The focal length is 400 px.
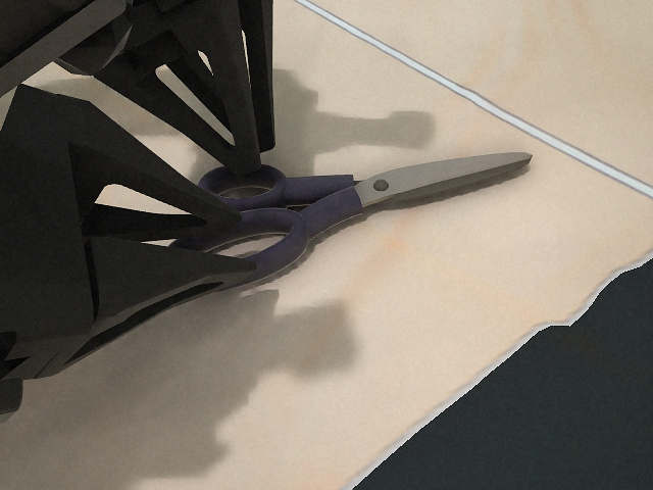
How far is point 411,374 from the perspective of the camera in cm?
16.4

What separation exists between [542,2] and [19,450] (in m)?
0.446

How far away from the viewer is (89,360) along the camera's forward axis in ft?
0.589

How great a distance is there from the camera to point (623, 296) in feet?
0.580

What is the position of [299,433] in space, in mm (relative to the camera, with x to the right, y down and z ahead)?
(-10, 73, 155)

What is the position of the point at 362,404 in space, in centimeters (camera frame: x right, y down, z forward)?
(1.4, 6.3, 15.9)

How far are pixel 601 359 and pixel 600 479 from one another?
0.147ft

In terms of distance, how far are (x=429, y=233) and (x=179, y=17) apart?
143mm

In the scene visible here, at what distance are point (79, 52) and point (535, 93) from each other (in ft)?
0.904

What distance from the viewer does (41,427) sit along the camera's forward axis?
164 mm

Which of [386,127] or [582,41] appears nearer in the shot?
[386,127]

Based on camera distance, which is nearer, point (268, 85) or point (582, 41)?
point (268, 85)

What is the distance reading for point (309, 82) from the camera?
292 mm

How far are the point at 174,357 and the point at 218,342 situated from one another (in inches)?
0.78

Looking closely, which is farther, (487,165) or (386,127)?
(386,127)

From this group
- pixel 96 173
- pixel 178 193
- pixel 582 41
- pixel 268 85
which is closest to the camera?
pixel 96 173

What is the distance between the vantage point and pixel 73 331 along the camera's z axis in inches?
3.62

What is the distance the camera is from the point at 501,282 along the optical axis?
0.185 metres

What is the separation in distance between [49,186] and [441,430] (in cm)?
15.1

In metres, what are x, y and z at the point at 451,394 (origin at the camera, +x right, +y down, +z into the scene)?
(0.049, 0.059, 0.158)

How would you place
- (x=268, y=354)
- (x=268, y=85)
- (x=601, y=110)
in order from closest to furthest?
(x=268, y=354), (x=268, y=85), (x=601, y=110)

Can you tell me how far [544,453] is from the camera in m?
0.145

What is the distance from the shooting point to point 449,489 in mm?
141
